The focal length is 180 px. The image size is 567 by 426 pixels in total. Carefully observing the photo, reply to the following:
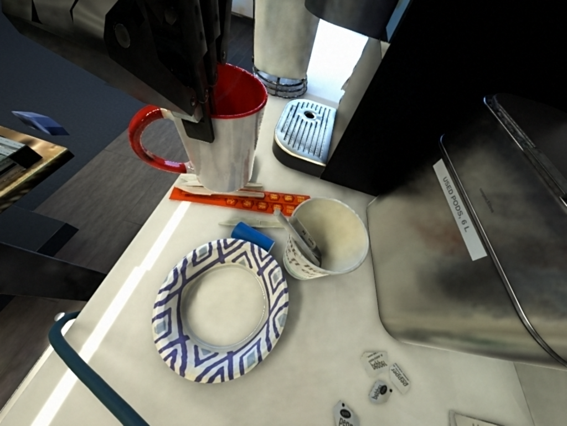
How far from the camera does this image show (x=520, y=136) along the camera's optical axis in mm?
154

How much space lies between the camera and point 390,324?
25.0cm

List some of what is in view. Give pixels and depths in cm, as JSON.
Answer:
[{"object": "dark blue tube", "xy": [125, 419], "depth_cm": 13.7}, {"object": "pepper packet", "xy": [383, 390], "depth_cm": 22.5}, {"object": "orange strip", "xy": [295, 200], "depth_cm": 33.8}, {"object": "drip tray", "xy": [295, 128], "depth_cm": 38.5}, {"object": "patterned paper dish", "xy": [205, 316], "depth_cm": 23.3}]

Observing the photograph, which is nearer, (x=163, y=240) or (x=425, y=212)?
(x=425, y=212)

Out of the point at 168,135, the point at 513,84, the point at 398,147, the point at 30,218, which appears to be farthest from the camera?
the point at 168,135

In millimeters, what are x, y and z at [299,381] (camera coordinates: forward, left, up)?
(219, -19, -203)

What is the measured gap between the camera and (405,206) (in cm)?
26.0

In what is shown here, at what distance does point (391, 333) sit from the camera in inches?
10.01

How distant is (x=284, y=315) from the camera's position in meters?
0.22

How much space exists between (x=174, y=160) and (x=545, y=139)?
1.67 meters

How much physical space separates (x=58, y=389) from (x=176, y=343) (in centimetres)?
12.0

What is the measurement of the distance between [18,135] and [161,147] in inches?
42.67

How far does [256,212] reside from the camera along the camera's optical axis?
0.32 metres

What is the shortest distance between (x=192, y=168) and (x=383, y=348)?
0.35 m

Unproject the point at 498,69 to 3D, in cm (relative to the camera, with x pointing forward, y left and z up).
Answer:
(18.9, -22.4, 14.9)

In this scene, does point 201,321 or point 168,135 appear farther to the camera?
point 168,135

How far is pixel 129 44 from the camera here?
0.06 metres

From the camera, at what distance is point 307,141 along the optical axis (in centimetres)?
37.5
